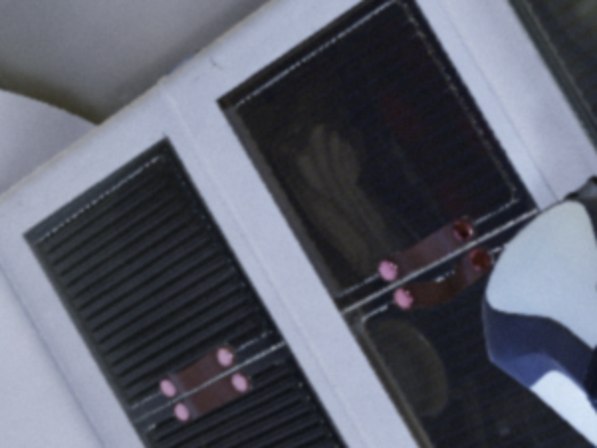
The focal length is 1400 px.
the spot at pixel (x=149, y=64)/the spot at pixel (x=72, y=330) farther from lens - the spot at pixel (x=149, y=64)
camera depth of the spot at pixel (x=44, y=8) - 1.51 meters
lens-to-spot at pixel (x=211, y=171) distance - 1.14 meters
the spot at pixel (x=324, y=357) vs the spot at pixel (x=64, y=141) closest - the spot at pixel (x=324, y=357)
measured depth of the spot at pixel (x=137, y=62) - 1.50 meters
